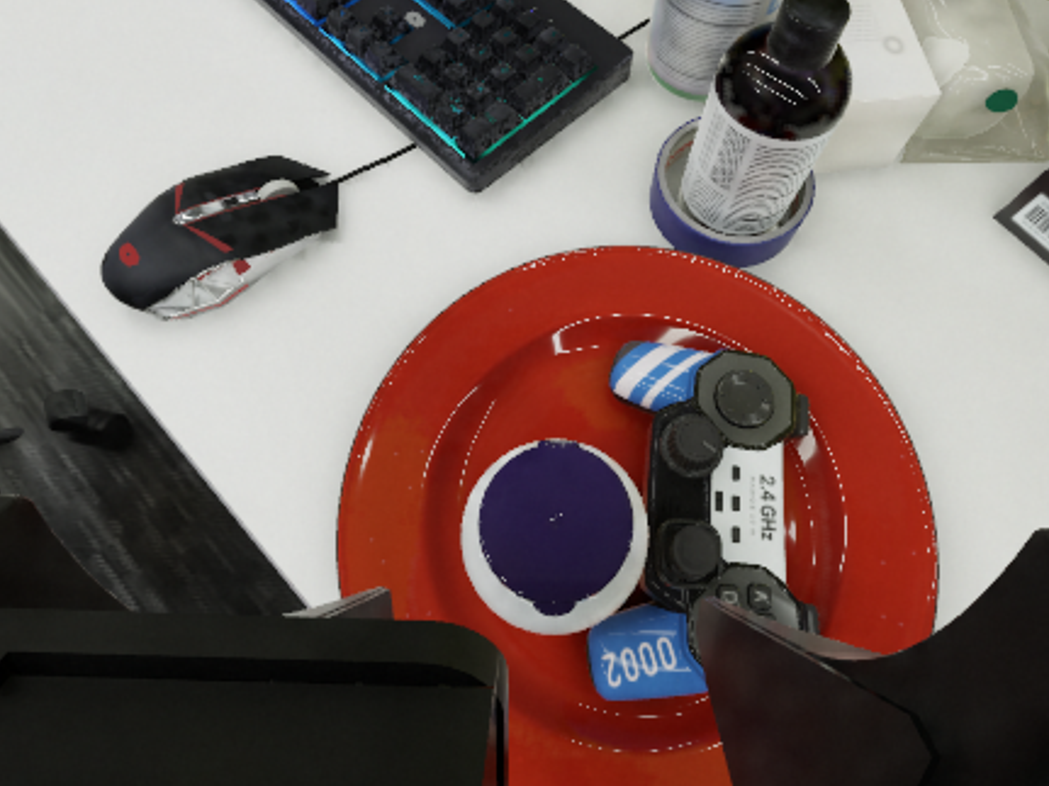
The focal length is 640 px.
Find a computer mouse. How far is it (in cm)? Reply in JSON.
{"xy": [220, 246], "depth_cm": 31.6}
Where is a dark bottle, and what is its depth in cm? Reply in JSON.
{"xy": [775, 137], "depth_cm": 27.3}
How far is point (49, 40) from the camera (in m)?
0.403
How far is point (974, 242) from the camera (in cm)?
36.6
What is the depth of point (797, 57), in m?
0.253
